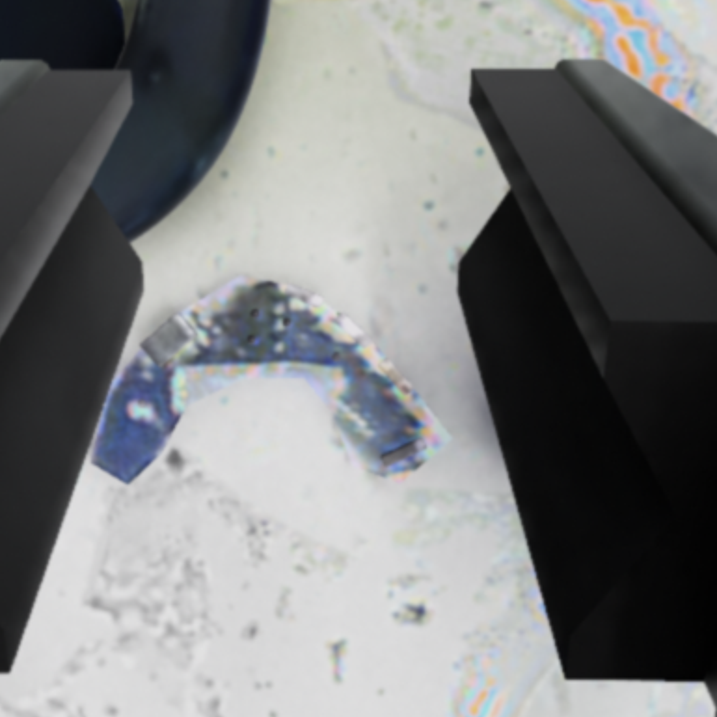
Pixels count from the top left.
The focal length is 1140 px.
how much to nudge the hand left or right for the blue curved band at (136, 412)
3.2 cm to the left.
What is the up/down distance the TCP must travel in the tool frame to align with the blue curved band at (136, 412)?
7.5 cm down.
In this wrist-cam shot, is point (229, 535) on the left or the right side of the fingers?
Left.
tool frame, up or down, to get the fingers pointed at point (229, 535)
Down.
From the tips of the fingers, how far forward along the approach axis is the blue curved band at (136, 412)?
Approximately 8.9 cm.
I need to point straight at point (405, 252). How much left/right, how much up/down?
1.9 cm to the right and 4.6 cm down.
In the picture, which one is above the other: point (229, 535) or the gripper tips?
The gripper tips.
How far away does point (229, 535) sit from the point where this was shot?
Approximately 22.1 cm.
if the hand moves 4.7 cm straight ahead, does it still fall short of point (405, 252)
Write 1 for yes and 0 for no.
1
